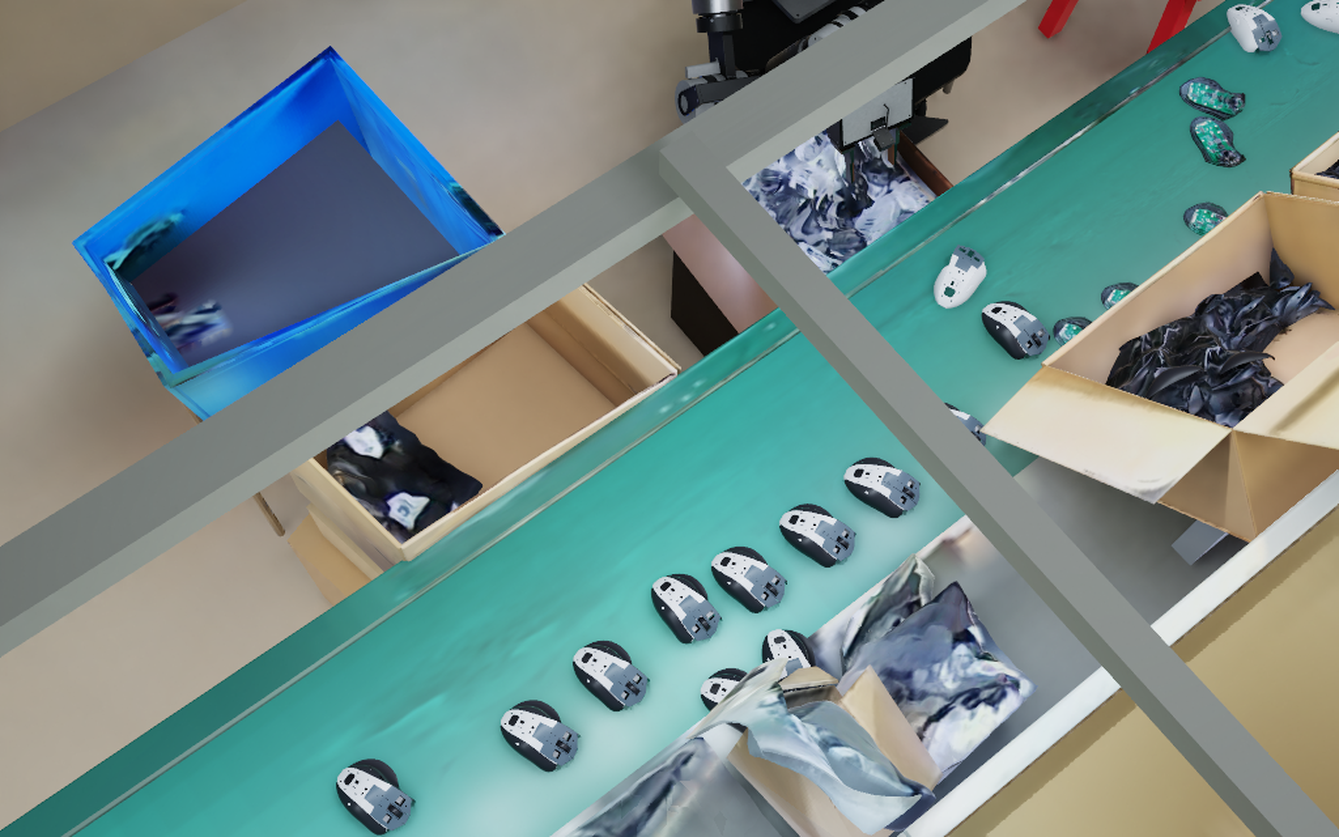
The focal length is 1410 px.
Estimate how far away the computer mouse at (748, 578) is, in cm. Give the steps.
Physical size ≈ 11.4 cm
Edges: (721, 551), (775, 605)
Size in pixels = sqrt((775 - 721)^2 + (605 - 551)^2) = 76 px
Distance = focal length * physical size / size in pixels = 1410 * 11.4 / 76 = 211.5 cm
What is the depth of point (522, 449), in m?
2.509
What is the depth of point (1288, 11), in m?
2.598
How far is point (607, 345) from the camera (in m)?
2.380
